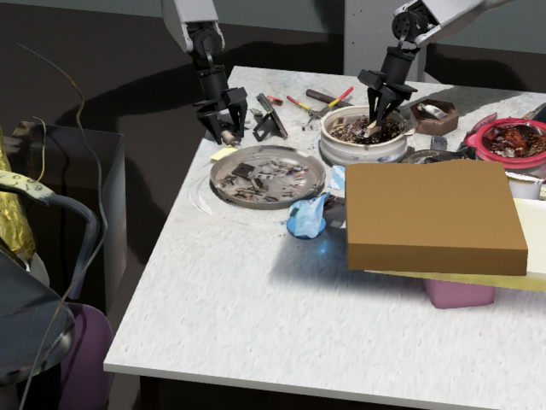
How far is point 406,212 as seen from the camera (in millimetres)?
3859

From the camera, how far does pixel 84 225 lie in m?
5.045

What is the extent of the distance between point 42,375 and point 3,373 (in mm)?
467

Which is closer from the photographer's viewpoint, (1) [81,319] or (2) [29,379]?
(2) [29,379]

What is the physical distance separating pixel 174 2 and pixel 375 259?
970 millimetres

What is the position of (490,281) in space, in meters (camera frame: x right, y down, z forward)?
(0.410, 0.144, 3.825)

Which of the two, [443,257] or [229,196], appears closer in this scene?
[443,257]

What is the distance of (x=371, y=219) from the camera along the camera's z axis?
3.836 meters

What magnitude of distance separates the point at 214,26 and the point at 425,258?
37.96 inches

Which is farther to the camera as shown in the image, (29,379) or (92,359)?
(92,359)

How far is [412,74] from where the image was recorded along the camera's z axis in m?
4.936

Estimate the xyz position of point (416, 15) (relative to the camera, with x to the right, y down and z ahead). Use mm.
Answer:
(300, -394, 4233)

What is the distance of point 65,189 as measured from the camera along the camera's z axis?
4.999 m

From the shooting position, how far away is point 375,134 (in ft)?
14.561

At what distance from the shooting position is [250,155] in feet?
14.526

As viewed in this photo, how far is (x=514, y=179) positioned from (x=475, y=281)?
332 mm

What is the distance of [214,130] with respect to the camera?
4462mm

